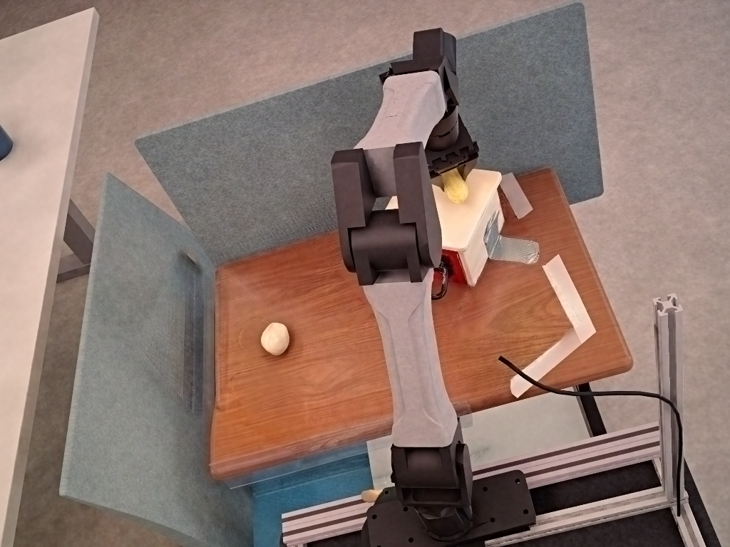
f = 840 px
### How far from the camera would you say the point at x=82, y=248 is?
1: 2.49 m 2: 1.61 m
1

### For this image, determine the depth of the pale potato at x=274, y=340.
1: 0.40 m 2: 1.26 m 3: 0.59 m 4: 0.86 m
2

### What depth does the camera see the point at x=55, y=328 at?
1: 4.29 m 2: 2.46 m 3: 1.40 m
2

### Check if the point at x=37, y=115 is closer to camera than the point at x=282, y=310.
1: No 2: Yes
1

### The point at x=298, y=43 — depth?
1: 1.74 m 2: 1.00 m 3: 5.28 m 4: 3.03 m
4

### Find the depth of the point at x=0, y=357.
1: 0.76 m 2: 2.50 m 3: 4.55 m 4: 1.38 m
4

### Check: the point at x=65, y=99 nearer than 0.93 m to camera?
1: Yes 2: No
2

### Kindly provide the distance between the pale potato at x=274, y=340 and the point at x=55, y=328.
1: 2.41 m 2: 1.42 m 3: 4.09 m 4: 0.83 m
2

